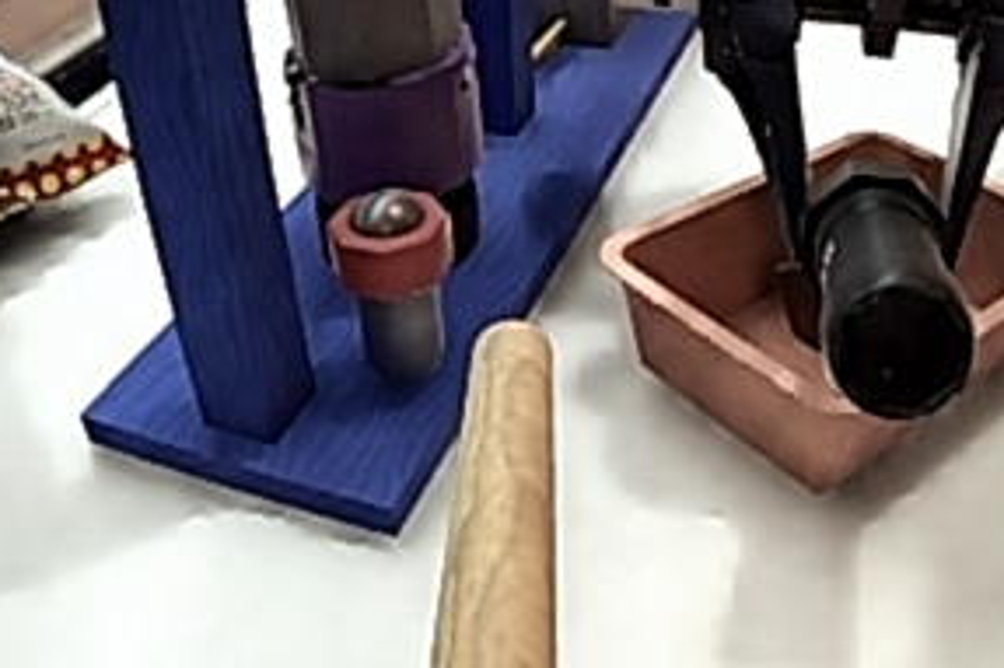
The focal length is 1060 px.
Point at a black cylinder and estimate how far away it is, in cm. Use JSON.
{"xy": [907, 330], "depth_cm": 25.4}
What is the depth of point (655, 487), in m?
0.299
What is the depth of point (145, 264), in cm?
40.5
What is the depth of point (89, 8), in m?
0.650
